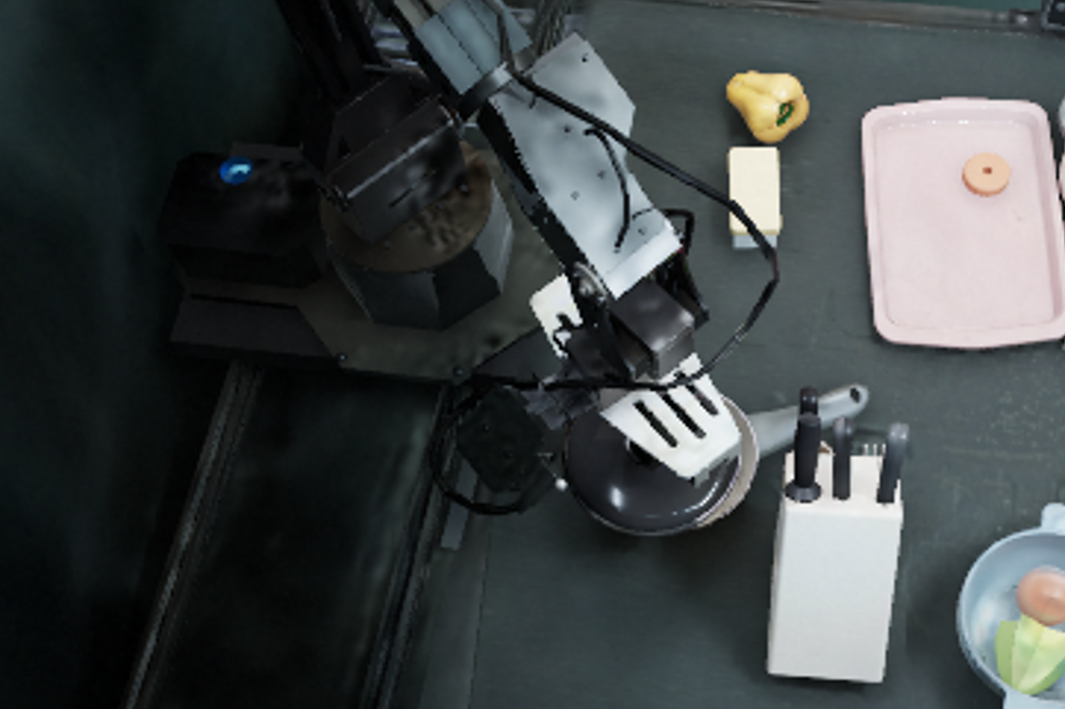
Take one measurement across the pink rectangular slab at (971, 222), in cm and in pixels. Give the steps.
Actual size ~ 15.0 cm
Edges: (868, 233), (1061, 214)
Size in the image = sqrt((1061 - 868)**2 + (233 - 214)**2) = 194 px
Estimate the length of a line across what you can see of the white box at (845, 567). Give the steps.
Actual size ~ 7.4 cm
Edges: (774, 561), (893, 571)
Size in the image = sqrt((893 - 774)**2 + (571 - 561)**2) = 119 px
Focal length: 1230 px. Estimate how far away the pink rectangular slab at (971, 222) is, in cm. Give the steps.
Distance = focal length * actual size / size in the image = 1230 * 15.0 / 194 = 95.1 cm
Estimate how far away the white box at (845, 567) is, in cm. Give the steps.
Distance = focal length * actual size / size in the image = 1230 * 7.4 / 119 = 76.5 cm
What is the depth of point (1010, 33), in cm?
103.6
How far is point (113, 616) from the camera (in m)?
0.885
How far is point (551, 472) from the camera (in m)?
0.669
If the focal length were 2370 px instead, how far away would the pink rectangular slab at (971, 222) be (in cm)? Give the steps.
Distance = focal length * actual size / size in the image = 2370 * 15.0 / 194 = 183.2 cm
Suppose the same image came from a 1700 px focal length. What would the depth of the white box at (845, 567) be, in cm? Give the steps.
Distance = focal length * actual size / size in the image = 1700 * 7.4 / 119 = 105.7 cm
